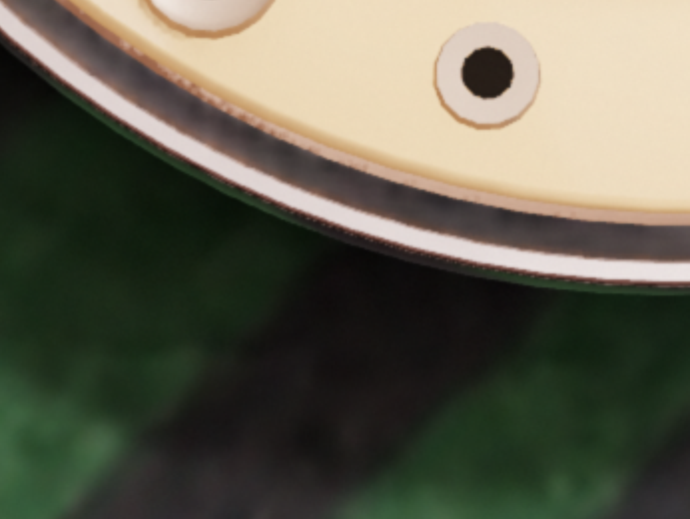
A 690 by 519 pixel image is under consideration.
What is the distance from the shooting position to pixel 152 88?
0.44m

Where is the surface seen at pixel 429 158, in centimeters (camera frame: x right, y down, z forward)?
(0.8, -1.0, 41.0)

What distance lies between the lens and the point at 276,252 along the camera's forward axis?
1.504 feet

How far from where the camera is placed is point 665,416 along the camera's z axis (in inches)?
17.99

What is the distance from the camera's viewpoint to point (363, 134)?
41.0 centimetres

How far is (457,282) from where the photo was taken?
45.9cm

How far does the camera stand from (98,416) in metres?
0.45

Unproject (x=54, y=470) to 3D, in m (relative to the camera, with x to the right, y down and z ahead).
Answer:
(-0.031, 0.023, 0.452)

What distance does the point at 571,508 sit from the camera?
0.45 meters

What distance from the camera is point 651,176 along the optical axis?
1.341 ft

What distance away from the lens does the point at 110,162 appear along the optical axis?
18.10 inches
